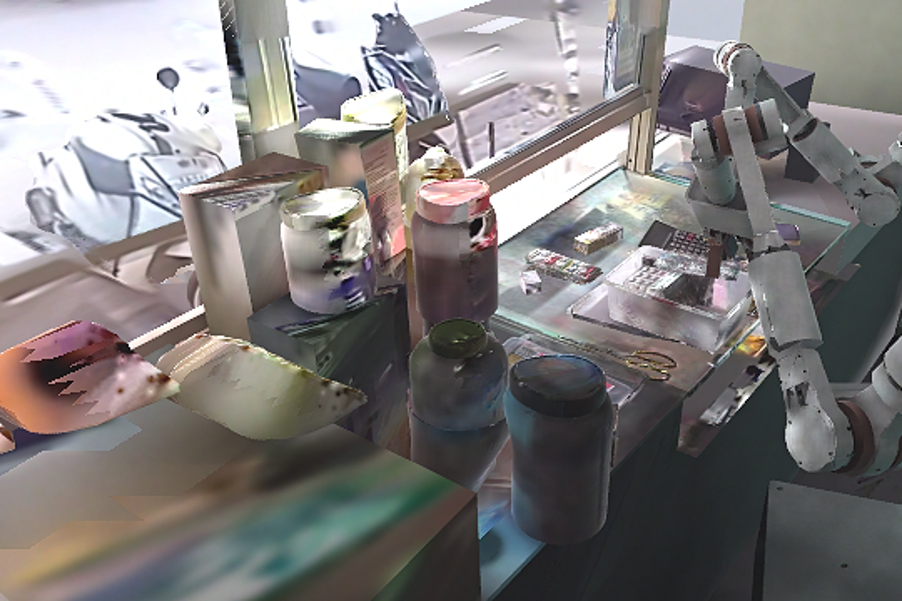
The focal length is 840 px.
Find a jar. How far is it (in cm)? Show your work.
Pixel: (326, 267)
Opposite edges: (320, 190), (337, 311)
Size in the image = √((337 - 320)² + (311 - 190)²) = 122 px
True size ≈ 14.9 cm
Distance = focal length × true size / size in the image = 840 × 14.9 / 122 = 102.6 cm
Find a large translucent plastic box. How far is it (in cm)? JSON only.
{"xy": [662, 318], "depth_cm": 139.8}
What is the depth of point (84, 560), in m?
0.755
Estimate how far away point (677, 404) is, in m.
1.288
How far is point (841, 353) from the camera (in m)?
2.164
